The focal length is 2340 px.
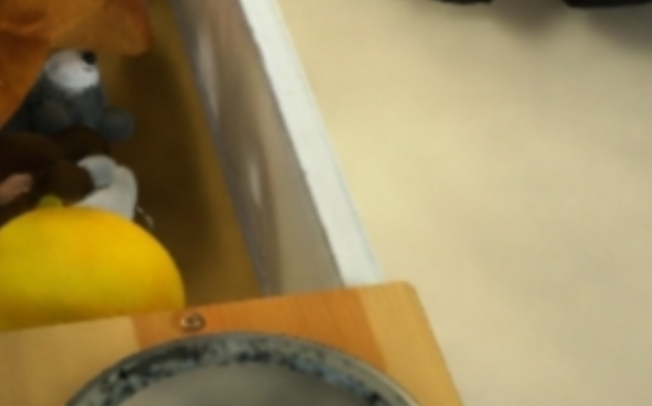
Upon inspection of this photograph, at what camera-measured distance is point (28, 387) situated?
1.949 ft

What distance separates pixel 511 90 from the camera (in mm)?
1657

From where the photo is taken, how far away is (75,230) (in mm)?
693

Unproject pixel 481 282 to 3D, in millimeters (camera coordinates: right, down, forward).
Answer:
(99, 51, 1499)

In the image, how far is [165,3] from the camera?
87.1cm

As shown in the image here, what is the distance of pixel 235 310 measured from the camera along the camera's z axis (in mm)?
620

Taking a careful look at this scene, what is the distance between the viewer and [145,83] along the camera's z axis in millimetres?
842

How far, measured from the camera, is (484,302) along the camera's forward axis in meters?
1.49

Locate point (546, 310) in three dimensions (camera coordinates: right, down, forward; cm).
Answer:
(13.9, 6.8, 148.2)

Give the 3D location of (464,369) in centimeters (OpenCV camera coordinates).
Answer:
(8.4, 10.2, 143.7)

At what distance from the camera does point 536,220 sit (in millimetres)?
1549

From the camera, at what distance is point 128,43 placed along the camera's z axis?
2.636 feet
